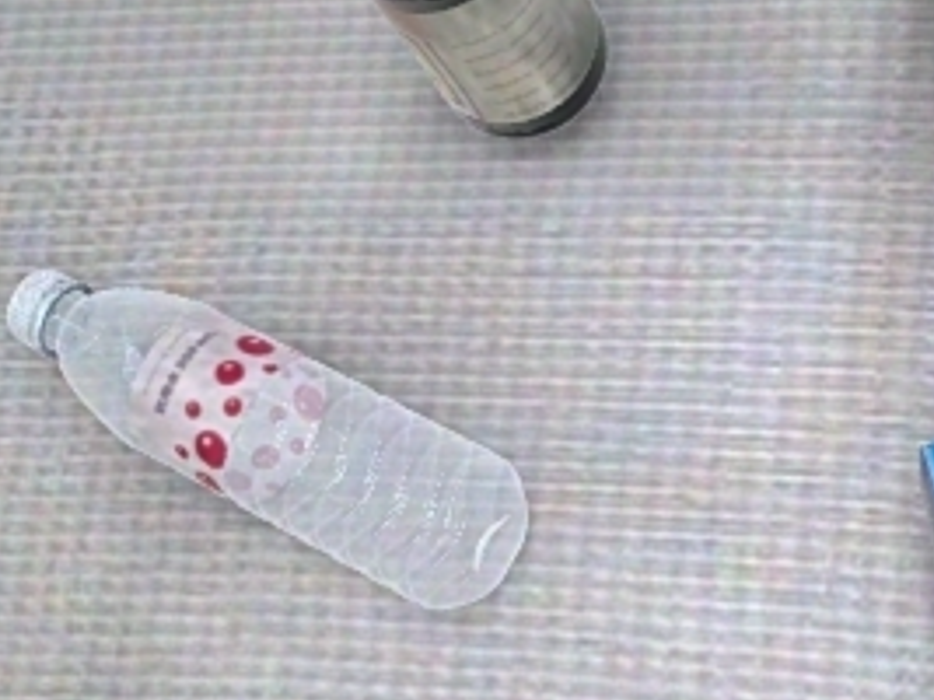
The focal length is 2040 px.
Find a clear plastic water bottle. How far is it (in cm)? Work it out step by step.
Location: (323, 470)
Edges: (49, 317), (513, 558)
Apparent span = sqrt((513 - 49)**2 + (558 - 317)**2) = 523 px
True span ~ 20.2 cm
Distance = focal length * true span / apparent span = 2040 * 20.2 / 523 = 78.8 cm
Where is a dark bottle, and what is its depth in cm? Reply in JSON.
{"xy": [519, 64], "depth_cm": 73.3}
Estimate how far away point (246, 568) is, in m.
0.786
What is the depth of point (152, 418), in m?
0.747
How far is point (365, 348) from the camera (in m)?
0.795
